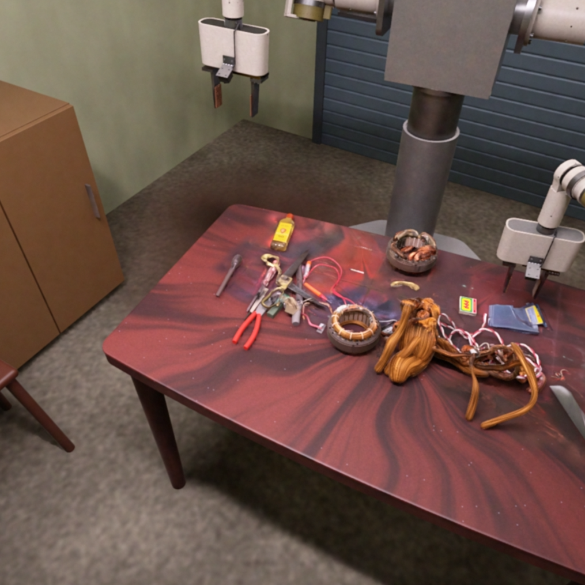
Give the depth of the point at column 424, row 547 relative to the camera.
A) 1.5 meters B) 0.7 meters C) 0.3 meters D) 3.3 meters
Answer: A)
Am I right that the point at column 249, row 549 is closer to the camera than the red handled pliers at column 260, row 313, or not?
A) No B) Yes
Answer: A)
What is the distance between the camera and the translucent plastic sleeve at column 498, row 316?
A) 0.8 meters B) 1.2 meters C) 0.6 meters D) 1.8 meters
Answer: B)
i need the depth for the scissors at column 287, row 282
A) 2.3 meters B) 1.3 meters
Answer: B)
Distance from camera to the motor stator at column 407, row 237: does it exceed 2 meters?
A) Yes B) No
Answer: B)
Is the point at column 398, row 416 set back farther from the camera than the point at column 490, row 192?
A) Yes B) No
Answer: B)
